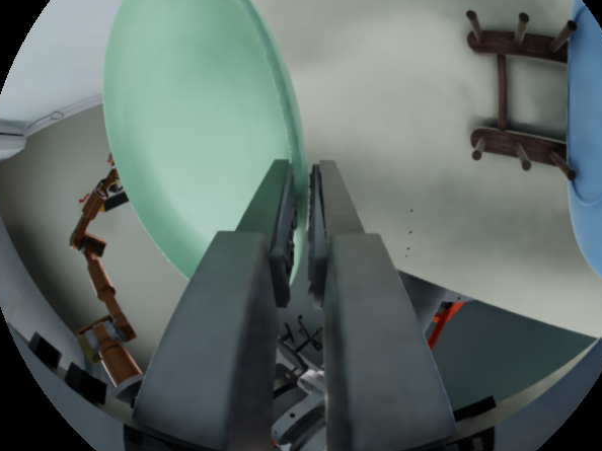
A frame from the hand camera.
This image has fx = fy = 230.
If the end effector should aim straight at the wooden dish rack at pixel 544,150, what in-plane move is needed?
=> right 220 millimeters, then up 2 millimeters
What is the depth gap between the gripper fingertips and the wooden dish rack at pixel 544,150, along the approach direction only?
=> approximately 73 millimeters
